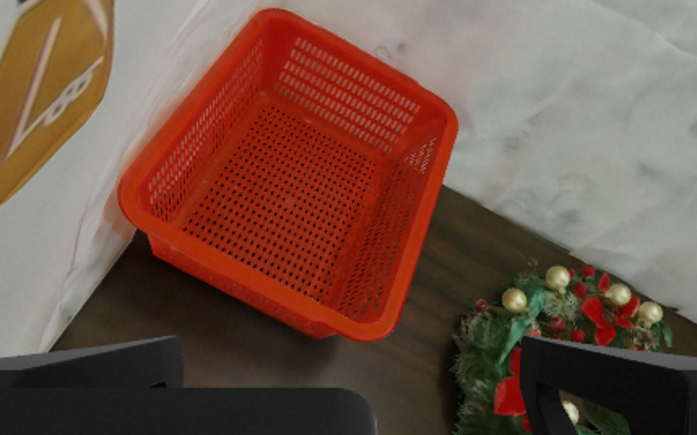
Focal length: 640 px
In this photo, of the red plastic basket at (322,320) and the red flower at (605,336), the more distant one is the red flower.
The z-distance from the camera to the green ribbon at (517,330) is 64.9 cm.
Point (177,8) is farther from the camera than point (242,429) by 26.0 cm.
Compared with point (343,331), point (481,312) is farther from the lens by 15.3 cm.
The z-distance from the camera to point (658,180) is 72.4 cm.
